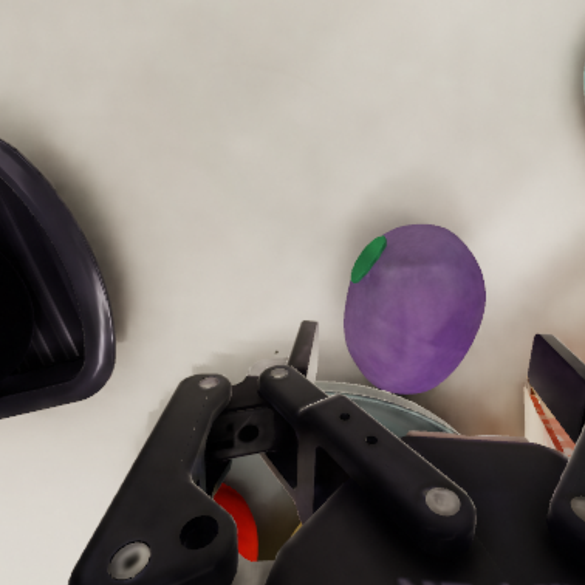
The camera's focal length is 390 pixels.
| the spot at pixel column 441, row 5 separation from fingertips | 16.2 centimeters |
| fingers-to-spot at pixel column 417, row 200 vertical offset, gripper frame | Up by 5.1 centimeters |
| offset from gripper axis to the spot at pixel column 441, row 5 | Right by 1.5 centimeters; up by 14.9 centimeters |
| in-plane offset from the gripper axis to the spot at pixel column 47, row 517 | Left by 25.1 centimeters; down by 18.0 centimeters |
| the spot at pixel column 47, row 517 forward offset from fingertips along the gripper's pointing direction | 6.7 centimeters |
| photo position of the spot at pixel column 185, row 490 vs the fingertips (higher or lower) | Lower |
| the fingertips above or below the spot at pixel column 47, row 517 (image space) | Above |
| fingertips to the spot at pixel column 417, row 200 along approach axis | 6.3 centimeters |
